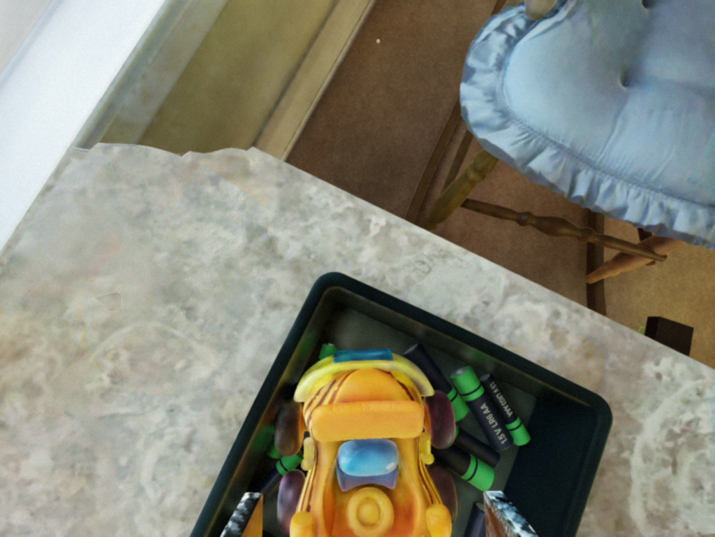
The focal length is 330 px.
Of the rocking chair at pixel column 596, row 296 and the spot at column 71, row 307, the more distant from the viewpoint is the rocking chair at pixel column 596, row 296.
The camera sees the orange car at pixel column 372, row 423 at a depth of 14.2 cm.
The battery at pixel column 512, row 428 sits 20.3 cm from the camera.
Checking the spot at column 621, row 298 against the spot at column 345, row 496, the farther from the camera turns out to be the spot at column 621, row 298.
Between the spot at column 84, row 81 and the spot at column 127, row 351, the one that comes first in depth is the spot at column 127, row 351.
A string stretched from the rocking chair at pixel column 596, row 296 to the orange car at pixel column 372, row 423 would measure 79.6 cm.
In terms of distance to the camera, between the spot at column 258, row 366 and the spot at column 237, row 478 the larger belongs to the spot at column 258, row 366.
